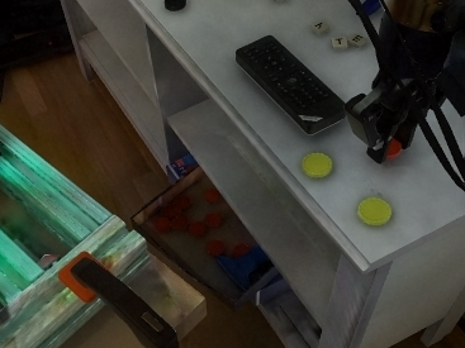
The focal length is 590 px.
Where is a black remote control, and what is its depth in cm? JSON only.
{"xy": [307, 100], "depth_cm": 67.5}
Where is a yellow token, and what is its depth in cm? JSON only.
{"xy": [376, 209], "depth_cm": 60.6}
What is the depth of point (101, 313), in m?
0.47
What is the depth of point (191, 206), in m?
1.17
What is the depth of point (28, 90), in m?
1.74
